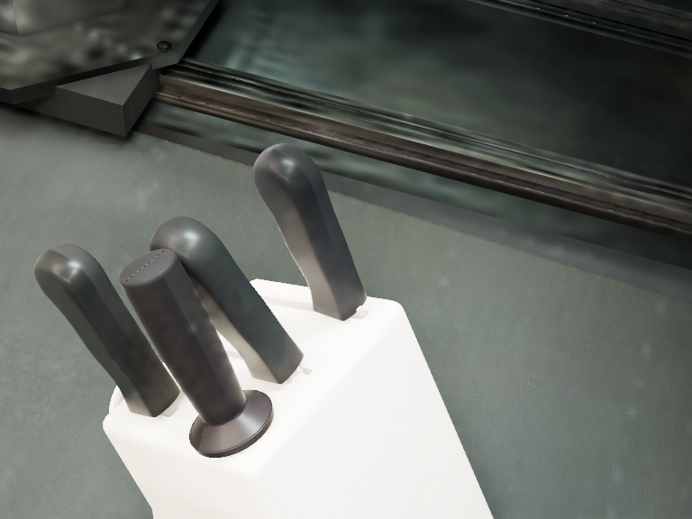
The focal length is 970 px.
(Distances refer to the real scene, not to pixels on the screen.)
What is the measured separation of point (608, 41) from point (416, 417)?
39.5cm

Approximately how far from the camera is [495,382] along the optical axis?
0.43m

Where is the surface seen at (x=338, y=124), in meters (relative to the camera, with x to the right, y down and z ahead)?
(-0.004, -0.070, 0.503)

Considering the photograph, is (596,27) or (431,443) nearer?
(431,443)

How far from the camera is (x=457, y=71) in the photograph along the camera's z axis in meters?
0.57

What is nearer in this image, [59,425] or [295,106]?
[59,425]

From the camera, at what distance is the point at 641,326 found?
18.05 inches

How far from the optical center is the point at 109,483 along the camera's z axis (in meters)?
0.38

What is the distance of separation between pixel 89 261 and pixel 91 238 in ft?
0.69

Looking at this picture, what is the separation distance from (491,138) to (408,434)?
0.26 meters

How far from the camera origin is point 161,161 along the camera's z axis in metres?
0.49

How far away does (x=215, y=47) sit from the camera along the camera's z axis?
56.1 centimetres

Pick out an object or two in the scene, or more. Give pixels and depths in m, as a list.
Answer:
- black-handled knife [314, 244]: 0.263 m
- toy knife [76, 286]: 0.252 m
- toy sharpening steel [164, 289]: 0.227 m

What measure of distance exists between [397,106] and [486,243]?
0.356 ft

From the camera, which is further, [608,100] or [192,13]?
[608,100]

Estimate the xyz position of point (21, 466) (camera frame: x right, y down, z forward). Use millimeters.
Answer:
(-127, 81, 381)

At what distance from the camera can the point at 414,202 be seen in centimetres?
49.8

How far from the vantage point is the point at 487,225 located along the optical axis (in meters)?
0.49
